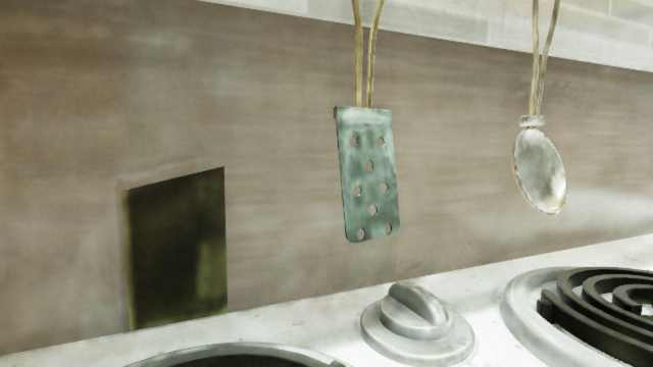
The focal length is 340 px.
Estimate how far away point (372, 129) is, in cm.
12.9
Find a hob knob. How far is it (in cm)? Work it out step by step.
Position in the image: (430, 322)
Edges: (383, 297), (452, 332)
Size in pixels = √((452 − 383)² + (332 − 297)²) = 77 px
Actual size ≈ 3.4 cm
Distance = focal length × actual size / size in pixels = 340 × 3.4 / 77 = 15.0 cm
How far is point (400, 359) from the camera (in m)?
0.136
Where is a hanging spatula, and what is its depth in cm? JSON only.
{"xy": [368, 130], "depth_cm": 12.7}
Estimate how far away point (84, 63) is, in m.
0.139
